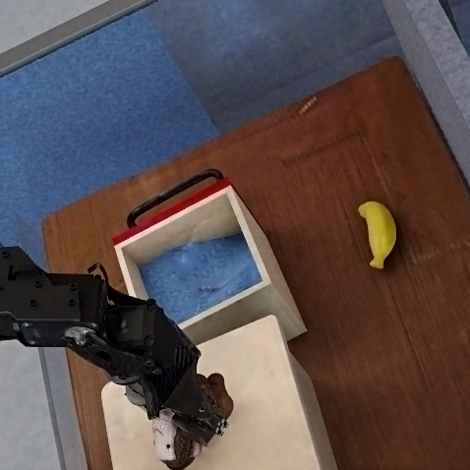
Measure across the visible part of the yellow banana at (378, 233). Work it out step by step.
Actual span ≈ 2.4 cm
Edge pixels: (368, 236), (396, 230)
Span in the image = √((396 − 368)² + (236 − 230)²) = 29 px
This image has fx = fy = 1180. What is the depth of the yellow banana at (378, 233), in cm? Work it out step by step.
Distance = focal length × actual span / span in the image = 1180 × 2.4 / 29 = 97.7 cm
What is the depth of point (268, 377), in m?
0.874
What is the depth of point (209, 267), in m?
1.030
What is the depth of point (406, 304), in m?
0.988
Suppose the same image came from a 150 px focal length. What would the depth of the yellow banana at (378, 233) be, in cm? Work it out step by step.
Distance = focal length × actual span / span in the image = 150 × 2.4 / 29 = 12.4 cm
